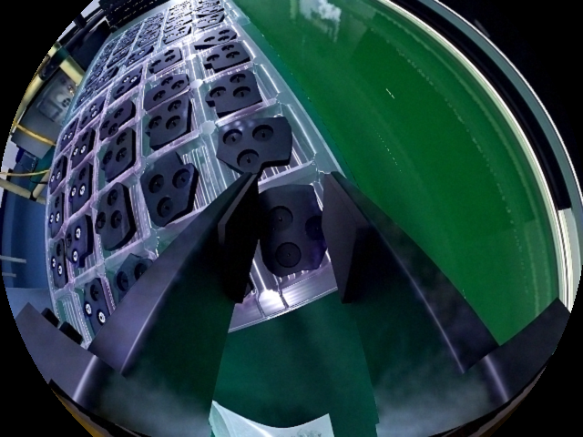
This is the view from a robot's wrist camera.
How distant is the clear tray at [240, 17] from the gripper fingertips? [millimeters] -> I'd put it at 265 mm.
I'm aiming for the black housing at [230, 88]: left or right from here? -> left
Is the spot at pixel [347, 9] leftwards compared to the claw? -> Nope.
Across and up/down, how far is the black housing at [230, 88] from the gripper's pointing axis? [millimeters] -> It's 46 mm to the left and 68 mm up in the gripper's frame.
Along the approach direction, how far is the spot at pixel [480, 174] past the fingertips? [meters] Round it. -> 0.04 m more.
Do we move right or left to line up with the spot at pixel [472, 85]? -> For the spot at pixel [472, 85], it's right.
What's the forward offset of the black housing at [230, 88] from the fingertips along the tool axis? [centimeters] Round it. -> 6 cm along the approach axis.
